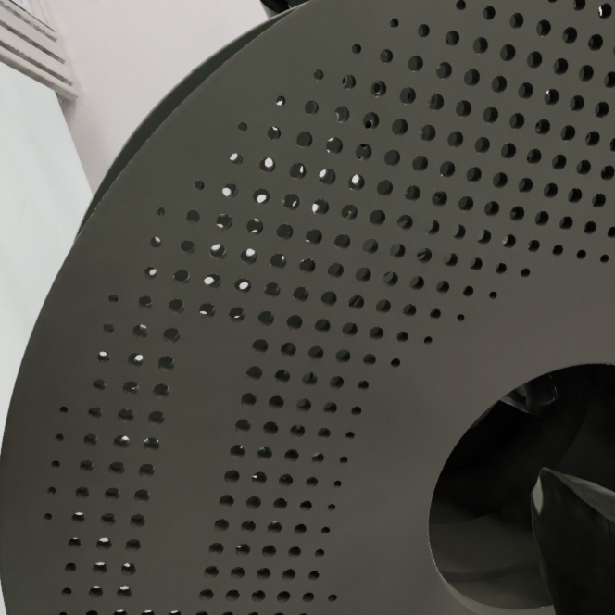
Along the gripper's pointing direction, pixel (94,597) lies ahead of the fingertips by 0.9 centimeters.
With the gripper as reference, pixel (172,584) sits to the left.
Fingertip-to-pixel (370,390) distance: 3.4 centimeters.
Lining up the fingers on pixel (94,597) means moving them 2.5 centimeters left and 0.7 centimeters down.
